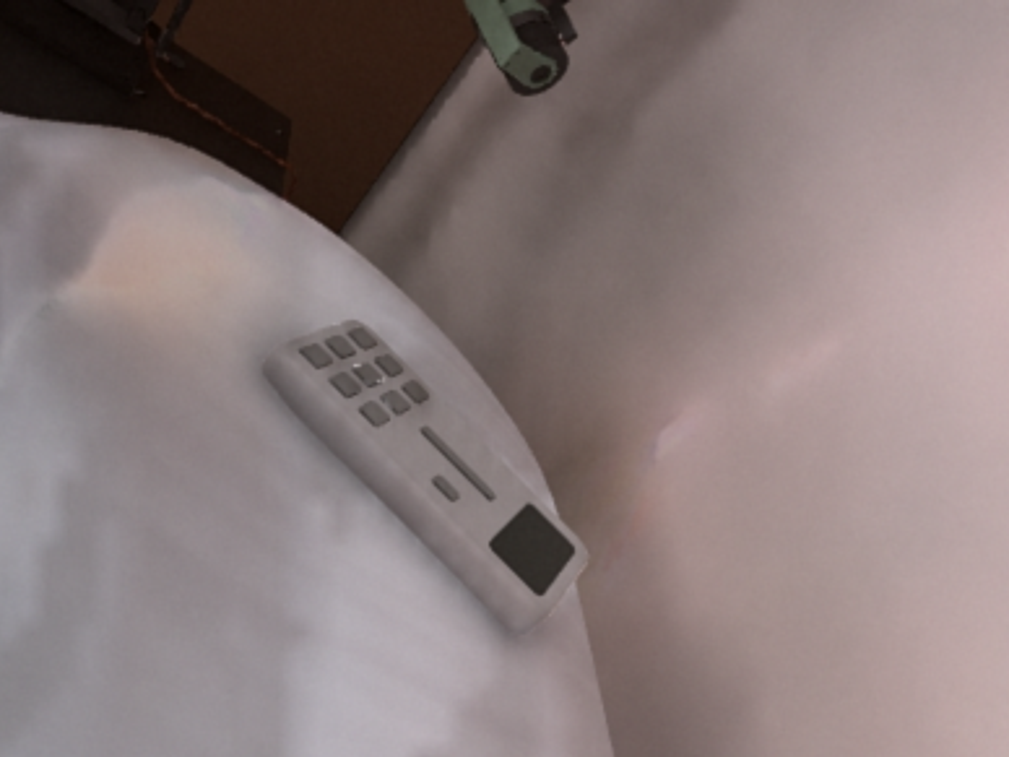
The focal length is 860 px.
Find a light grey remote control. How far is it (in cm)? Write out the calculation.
Position in the image: (505, 537)
Edge pixels: (297, 335), (559, 600)
Apparent size = √((559 - 297)² + (600 - 335)²) = 373 px
True size ≈ 14.9 cm
Distance from the camera = focal length × true size / apparent size = 860 × 14.9 / 373 = 34.4 cm
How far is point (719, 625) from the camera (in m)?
0.599
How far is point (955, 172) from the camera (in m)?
0.593
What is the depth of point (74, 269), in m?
0.272
